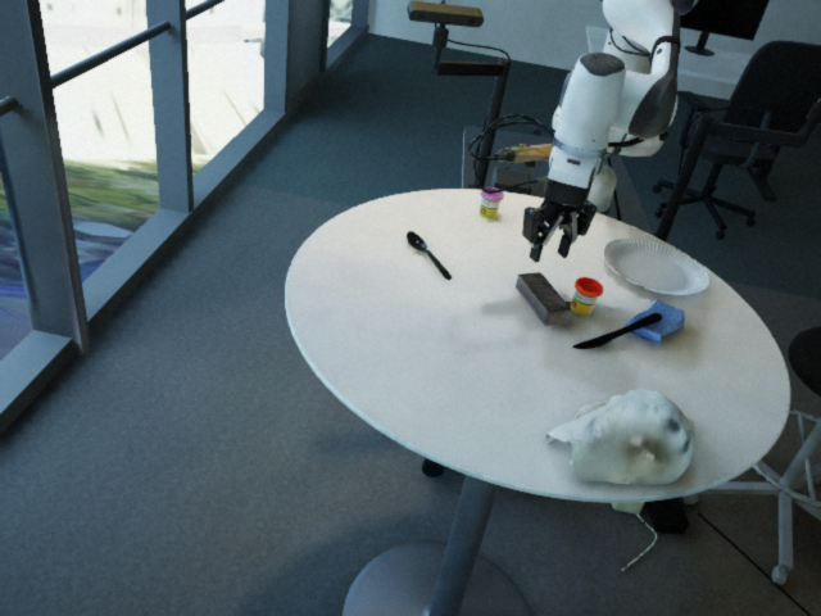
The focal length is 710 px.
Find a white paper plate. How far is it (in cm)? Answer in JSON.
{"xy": [661, 275], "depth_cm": 146.2}
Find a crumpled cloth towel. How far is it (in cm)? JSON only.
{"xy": [660, 442], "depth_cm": 97.6}
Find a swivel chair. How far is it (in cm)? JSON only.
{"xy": [795, 480], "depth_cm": 233.7}
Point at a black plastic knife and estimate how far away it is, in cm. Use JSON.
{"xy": [597, 340], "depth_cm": 123.3}
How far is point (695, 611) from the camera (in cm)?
209.7
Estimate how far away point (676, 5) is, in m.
1.381
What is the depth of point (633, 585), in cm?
214.0
